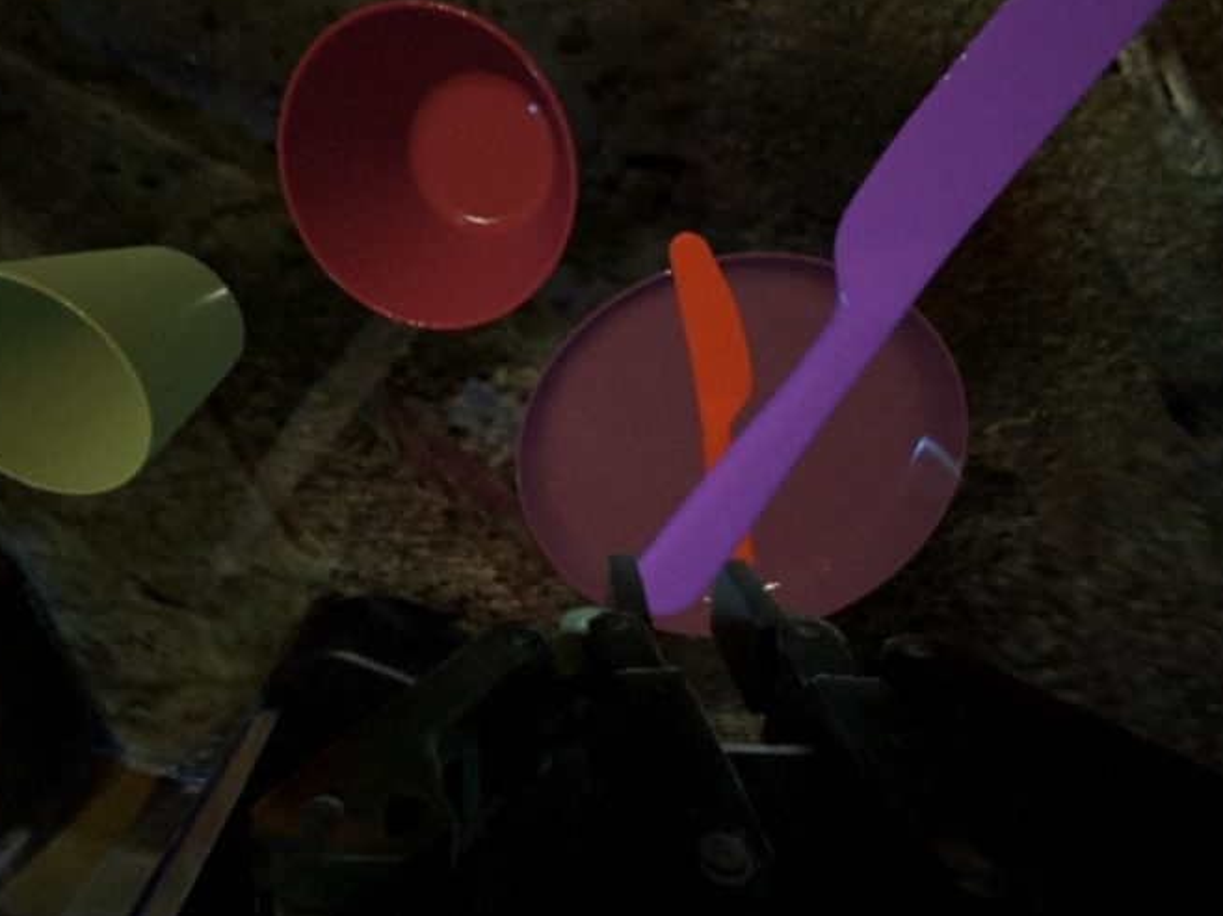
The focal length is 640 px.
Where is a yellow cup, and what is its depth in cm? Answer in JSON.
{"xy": [0, 361], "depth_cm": 22.7}
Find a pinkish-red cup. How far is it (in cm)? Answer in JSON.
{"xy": [430, 130], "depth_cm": 23.1}
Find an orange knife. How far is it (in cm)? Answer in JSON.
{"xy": [710, 294], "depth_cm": 23.2}
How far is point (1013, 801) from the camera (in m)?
0.103
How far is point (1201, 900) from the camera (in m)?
0.075
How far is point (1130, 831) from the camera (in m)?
0.083
